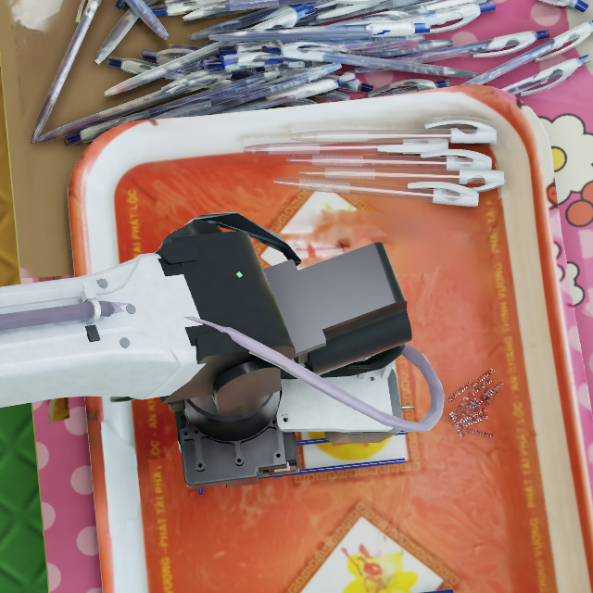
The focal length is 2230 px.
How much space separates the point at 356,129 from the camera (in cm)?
149.0

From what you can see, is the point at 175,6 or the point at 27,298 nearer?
the point at 27,298

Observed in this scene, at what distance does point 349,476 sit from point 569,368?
0.514 ft

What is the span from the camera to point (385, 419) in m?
1.140

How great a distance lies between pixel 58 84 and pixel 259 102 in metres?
0.138

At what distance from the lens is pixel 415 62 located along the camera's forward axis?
1.516 metres

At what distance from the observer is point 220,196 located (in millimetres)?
1488

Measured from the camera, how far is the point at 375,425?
129.4 centimetres

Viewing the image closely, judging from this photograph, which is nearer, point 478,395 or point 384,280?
point 384,280

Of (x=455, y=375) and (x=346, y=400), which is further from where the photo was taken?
(x=455, y=375)

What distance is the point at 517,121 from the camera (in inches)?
58.35

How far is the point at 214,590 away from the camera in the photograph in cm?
140.4

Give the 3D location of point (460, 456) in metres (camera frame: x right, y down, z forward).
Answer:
(0.106, 0.103, 1.431)

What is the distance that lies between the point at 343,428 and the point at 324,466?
14.8cm

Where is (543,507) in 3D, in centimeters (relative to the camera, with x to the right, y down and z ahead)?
(15.8, 13.4, 142.0)

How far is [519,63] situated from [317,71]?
14.0 centimetres

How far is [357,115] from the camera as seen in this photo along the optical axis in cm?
148.2
